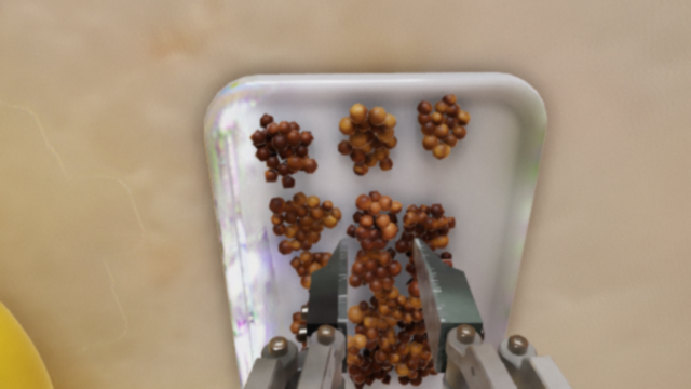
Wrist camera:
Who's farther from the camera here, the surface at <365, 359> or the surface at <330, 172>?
the surface at <365, 359>

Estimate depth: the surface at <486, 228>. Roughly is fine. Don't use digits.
twenty-four centimetres

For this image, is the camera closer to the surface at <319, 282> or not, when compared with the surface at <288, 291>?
yes

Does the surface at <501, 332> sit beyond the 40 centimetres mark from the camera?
no

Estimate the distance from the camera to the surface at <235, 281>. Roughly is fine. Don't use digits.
twenty-four centimetres

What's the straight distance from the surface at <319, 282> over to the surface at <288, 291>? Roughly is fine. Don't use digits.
nine centimetres

